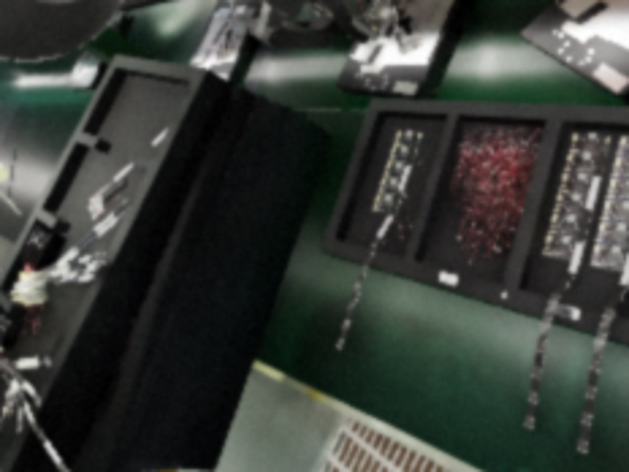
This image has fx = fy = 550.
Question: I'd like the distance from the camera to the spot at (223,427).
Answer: 758 millimetres

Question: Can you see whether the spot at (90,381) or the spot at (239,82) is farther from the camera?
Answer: The spot at (239,82)

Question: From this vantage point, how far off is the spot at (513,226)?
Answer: 599 millimetres

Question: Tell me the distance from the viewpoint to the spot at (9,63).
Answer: 1908 millimetres

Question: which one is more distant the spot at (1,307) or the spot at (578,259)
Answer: The spot at (1,307)

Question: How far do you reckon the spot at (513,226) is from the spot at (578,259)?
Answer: 71 millimetres

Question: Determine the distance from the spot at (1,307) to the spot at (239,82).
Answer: 550 millimetres

